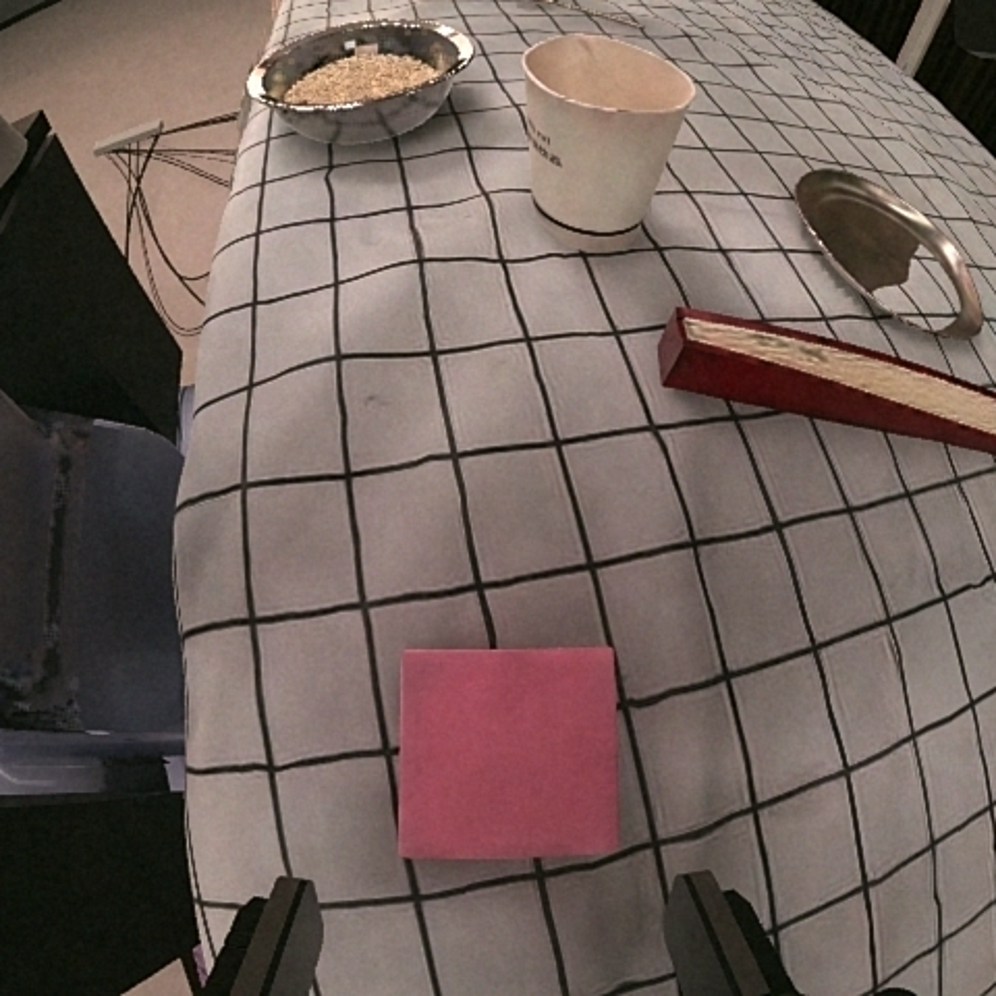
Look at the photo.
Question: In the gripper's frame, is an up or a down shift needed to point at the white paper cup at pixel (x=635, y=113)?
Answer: up

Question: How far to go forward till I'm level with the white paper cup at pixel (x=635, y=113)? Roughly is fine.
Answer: about 10 cm

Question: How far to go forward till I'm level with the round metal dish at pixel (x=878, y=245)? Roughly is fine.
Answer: about 20 cm

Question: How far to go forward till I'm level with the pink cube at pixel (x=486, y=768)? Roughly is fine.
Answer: about 2 cm

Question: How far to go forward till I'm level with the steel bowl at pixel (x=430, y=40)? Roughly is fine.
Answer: about 24 cm

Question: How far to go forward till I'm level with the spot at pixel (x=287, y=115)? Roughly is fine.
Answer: about 20 cm

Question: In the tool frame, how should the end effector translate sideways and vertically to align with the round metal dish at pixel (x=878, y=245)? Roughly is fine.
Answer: right by 24 cm, then up by 21 cm

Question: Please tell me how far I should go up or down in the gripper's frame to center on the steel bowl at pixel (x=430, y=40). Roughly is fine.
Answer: up by 35 cm

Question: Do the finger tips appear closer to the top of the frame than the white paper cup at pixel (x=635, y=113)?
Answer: no

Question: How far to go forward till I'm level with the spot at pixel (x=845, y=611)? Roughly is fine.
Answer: about 9 cm

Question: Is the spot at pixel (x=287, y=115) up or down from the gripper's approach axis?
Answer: up

